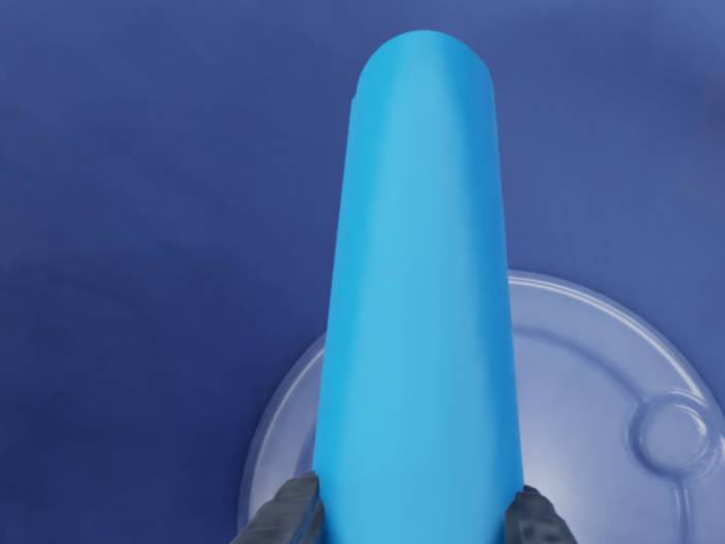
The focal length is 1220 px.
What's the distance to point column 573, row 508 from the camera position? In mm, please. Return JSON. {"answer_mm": 433}
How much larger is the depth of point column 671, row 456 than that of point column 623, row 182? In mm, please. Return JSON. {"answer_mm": 72}
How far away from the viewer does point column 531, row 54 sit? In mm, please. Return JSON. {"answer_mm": 317}
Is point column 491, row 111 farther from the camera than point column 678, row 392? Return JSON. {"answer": false}
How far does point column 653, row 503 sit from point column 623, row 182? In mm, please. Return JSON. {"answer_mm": 129}
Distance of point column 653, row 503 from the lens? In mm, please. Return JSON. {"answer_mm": 429}
